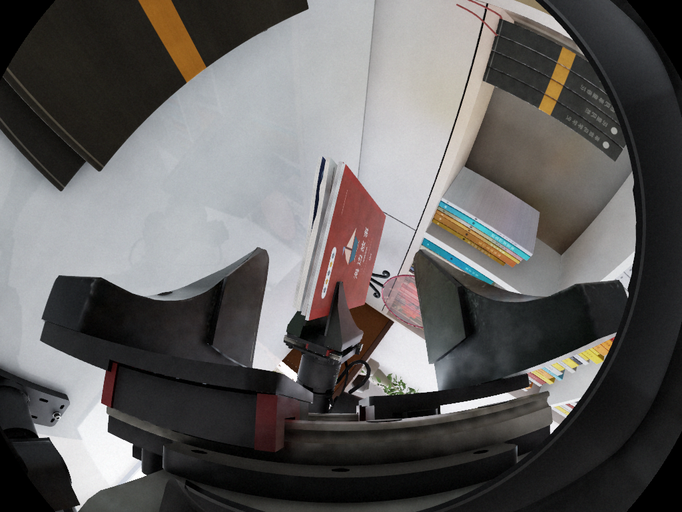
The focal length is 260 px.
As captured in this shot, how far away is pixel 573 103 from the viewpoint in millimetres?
209

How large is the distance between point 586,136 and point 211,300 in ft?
1.454

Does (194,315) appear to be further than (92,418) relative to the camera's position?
No

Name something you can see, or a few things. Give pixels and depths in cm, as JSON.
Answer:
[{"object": "shelf book", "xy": [613, 151], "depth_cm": 20.1}, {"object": "red storybook", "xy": [341, 243], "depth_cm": 29.7}, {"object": "books", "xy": [511, 239], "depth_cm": 45.4}]

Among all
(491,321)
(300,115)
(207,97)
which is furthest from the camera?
(300,115)

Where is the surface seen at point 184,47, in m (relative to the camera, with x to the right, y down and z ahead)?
(-0.109, -0.144, 0.119)

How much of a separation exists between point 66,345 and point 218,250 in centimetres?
33.6

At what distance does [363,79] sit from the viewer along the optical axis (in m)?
0.386

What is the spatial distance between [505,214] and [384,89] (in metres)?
0.360

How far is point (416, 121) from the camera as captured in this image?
1.318 ft

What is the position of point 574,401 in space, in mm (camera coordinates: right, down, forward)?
(784, 487, 542)

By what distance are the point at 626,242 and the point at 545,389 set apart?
785 millimetres

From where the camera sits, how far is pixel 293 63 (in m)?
0.258

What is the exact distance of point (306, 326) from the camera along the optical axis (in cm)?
32.5

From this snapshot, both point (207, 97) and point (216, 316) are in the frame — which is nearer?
point (216, 316)

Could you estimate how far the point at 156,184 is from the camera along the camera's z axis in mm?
211

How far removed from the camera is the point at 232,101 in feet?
0.753

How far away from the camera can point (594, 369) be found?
524 mm
